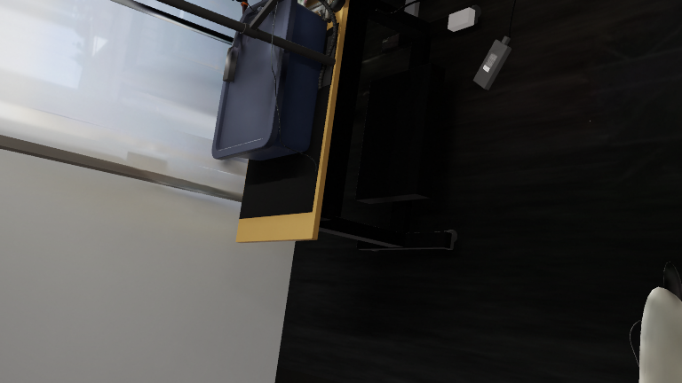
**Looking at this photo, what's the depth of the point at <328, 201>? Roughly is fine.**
About 3.2 m

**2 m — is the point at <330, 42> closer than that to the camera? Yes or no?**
No

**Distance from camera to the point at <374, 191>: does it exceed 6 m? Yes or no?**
No

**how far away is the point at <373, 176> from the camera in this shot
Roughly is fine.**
About 3.6 m

